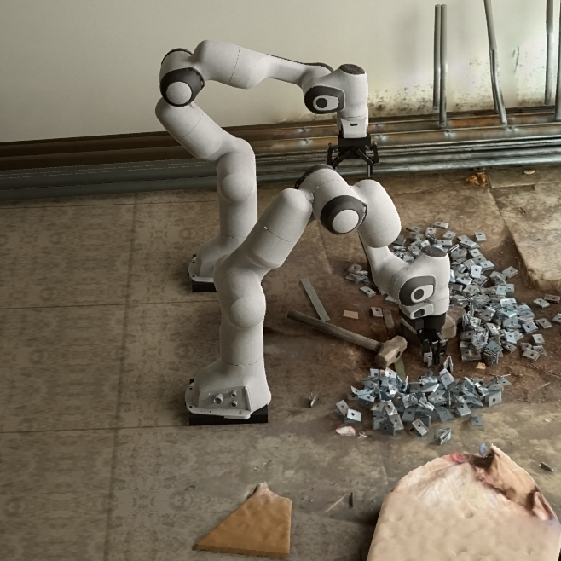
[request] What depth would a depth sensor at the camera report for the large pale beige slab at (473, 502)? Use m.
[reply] 3.86
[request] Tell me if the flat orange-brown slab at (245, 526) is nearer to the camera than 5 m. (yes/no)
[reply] Yes
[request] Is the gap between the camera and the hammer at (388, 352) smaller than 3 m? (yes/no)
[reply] No
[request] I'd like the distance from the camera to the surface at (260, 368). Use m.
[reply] 4.20
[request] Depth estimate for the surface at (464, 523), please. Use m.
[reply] 3.79
